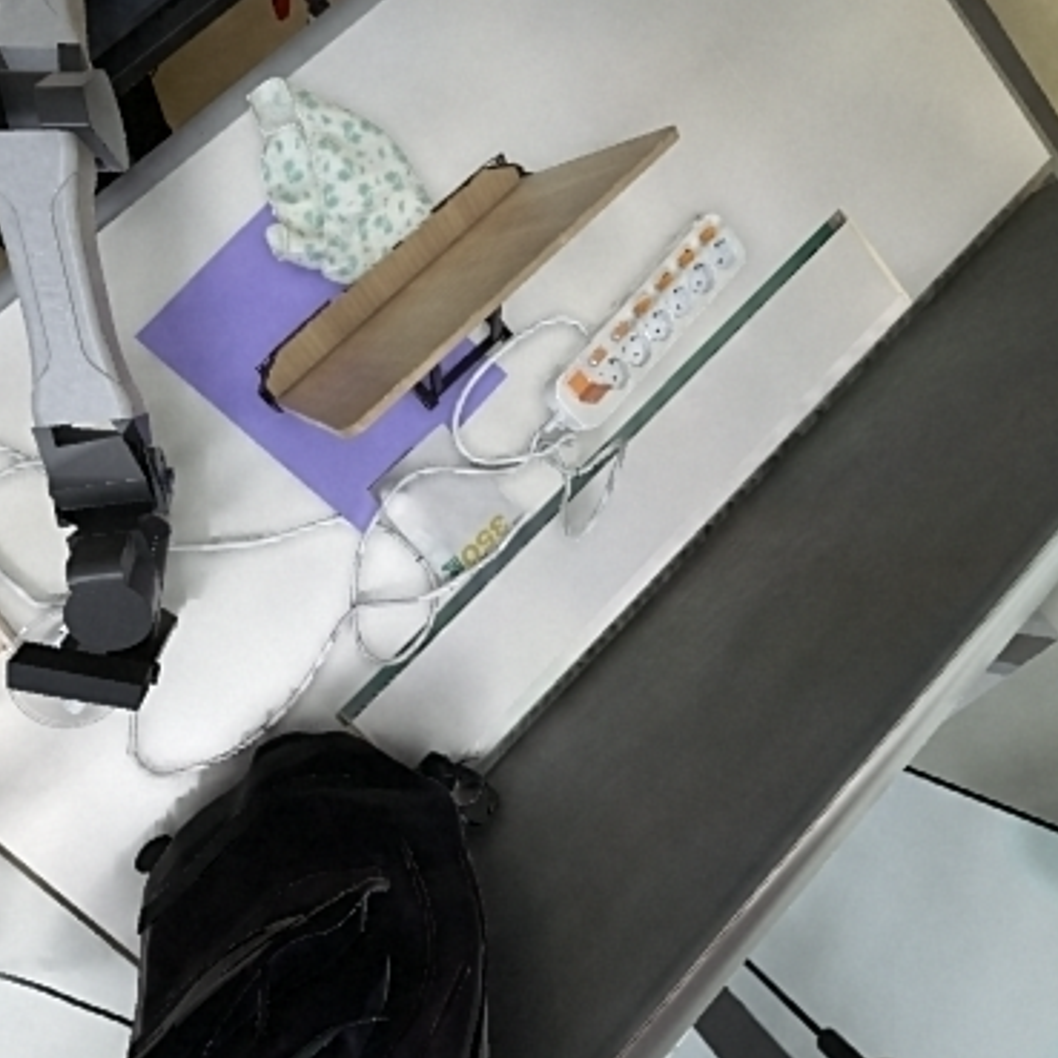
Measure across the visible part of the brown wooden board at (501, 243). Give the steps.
True span ≈ 40.1 cm
Endpoints: (306, 421), (608, 146)
Span in the image = √((608 − 306)² + (421 − 146)²) = 408 px
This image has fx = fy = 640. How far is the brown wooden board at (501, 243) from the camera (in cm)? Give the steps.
Distance = focal length × true span ÷ span in the image = 640 × 40.1 ÷ 408 = 62.9 cm
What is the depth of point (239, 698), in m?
0.72
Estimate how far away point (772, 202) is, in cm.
84.6
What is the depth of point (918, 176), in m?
0.89
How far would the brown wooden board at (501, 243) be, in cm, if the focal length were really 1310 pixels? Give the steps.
Distance = focal length × true span ÷ span in the image = 1310 × 40.1 ÷ 408 = 128.8 cm
